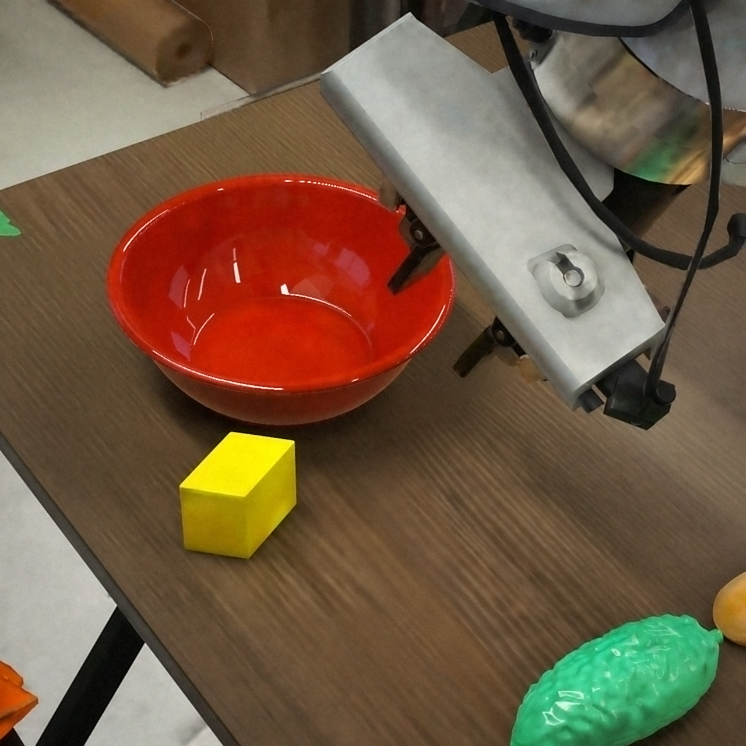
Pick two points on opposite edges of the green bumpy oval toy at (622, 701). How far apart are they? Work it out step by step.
True size: about 4.1 cm
Opposite edges: (592, 640), (640, 739)
Apparent size = sqrt((640 - 592)^2 + (739 - 640)^2) = 110 px
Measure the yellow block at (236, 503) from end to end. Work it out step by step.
True size: about 5.2 cm
Opposite edges: (229, 555), (246, 434)
Apparent size = sqrt((246 - 229)^2 + (555 - 434)^2) = 122 px
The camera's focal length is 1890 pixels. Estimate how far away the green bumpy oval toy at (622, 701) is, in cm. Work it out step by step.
Distance from the camera = focal length * true size / apparent size = 1890 * 4.1 / 110 = 70.4 cm
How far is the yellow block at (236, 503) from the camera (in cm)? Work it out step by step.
Distance from the camera = focal length * true size / apparent size = 1890 * 5.2 / 122 = 80.6 cm
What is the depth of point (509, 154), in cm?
60.6
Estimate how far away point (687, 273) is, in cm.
54.8
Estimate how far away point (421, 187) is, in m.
0.601
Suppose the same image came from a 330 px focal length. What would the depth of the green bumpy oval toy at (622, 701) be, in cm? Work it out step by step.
Distance from the camera = focal length * true size / apparent size = 330 * 4.1 / 110 = 12.3 cm
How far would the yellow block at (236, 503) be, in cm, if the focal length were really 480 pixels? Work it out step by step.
Distance from the camera = focal length * true size / apparent size = 480 * 5.2 / 122 = 20.5 cm
